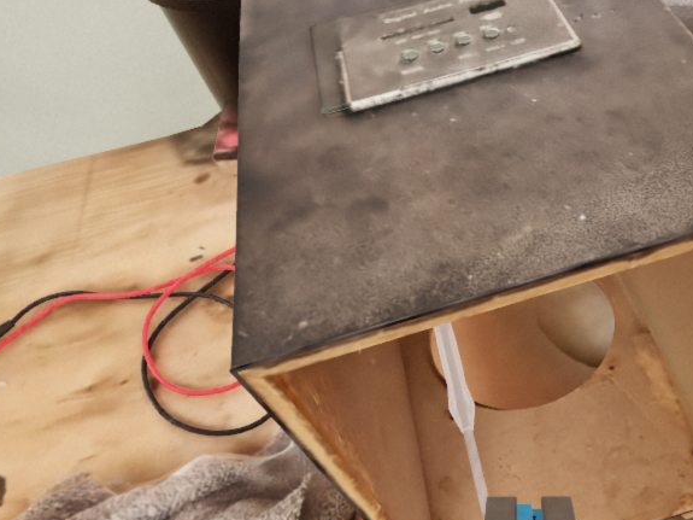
For this image, determine the depth of the small clear handled screwdriver near (460, 401). Use a full sentence.
Answer: The estimated depth of the small clear handled screwdriver near (460, 401) from the camera is 34.3cm.
Could you tell me how far apart the open speaker cabinet near (460, 72) and the point at (622, 56) really are? Use a full sentence.
Answer: In the real scene, the open speaker cabinet near (460, 72) and the point at (622, 56) are separated by 5.2cm, point to point.
Ranking the point at (398, 273) and the point at (622, 56) by distance from the camera, which comes out farther? Use a full sentence.
Answer: Of the point at (398, 273) and the point at (622, 56), the camera is farther from the point at (622, 56).
How far from the small clear handled screwdriver near (460, 401) is the point at (494, 296)? Use a full sentence.
Answer: The segment joining the point at (494, 296) and the small clear handled screwdriver near (460, 401) has a length of 20.0cm.
Guess how far the open speaker cabinet near (460, 72) is from the lens. Use a full sentence.
Answer: In camera coordinates, the open speaker cabinet near (460, 72) has a depth of 20.8cm.
